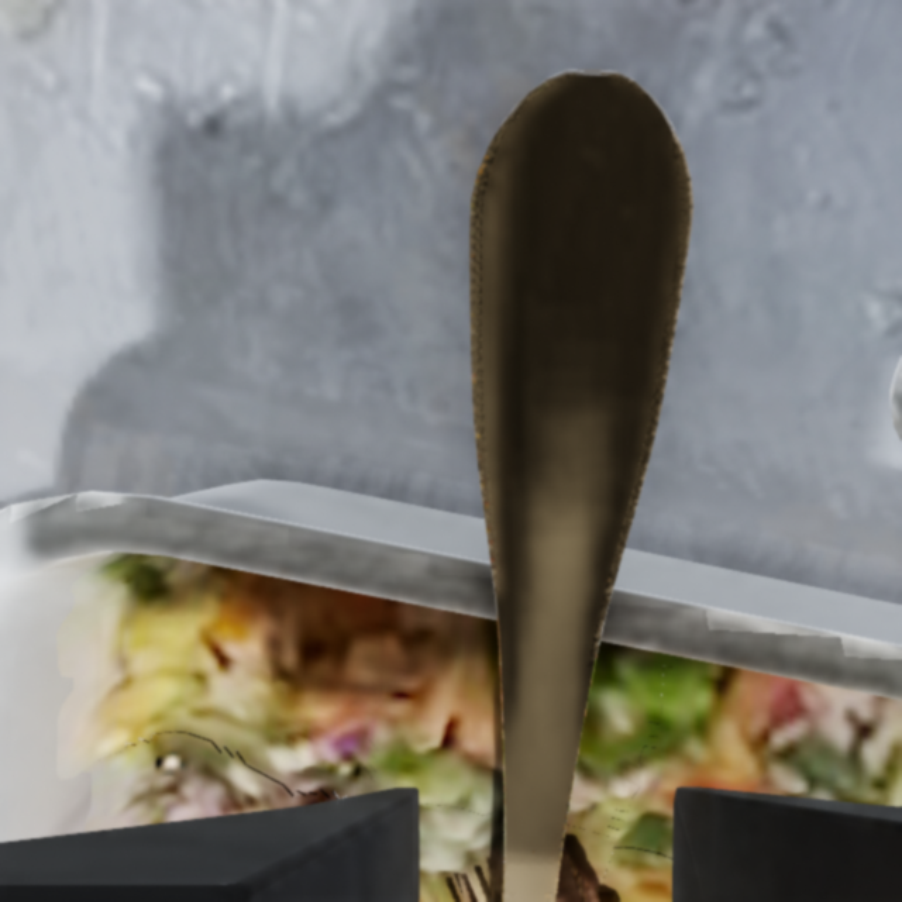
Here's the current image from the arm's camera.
In the photo, the spot at pixel x=426, y=763 is found to the left of the gripper.
In the photo, the spot at pixel x=649, y=877 is found to the right of the gripper.
In the photo, the spot at pixel x=40, y=801 is found to the left of the gripper.
The approach-axis offset between the TCP and the spot at pixel x=426, y=763 is 1.6 inches.
